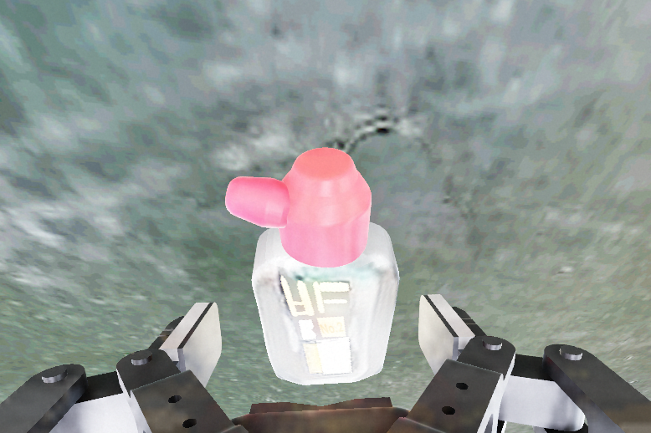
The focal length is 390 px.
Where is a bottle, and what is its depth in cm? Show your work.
Position in the image: (340, 324)
Endpoints: (258, 308), (396, 300)
Apparent size = √((396 - 258)² + (308 - 300)²) = 138 px
Real size ≈ 4.8 cm
Depth = focal length · real size / apparent size = 390 · 4.8 / 138 = 13.6 cm
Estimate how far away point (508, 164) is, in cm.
12.9
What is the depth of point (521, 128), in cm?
11.9
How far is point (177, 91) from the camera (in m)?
0.105
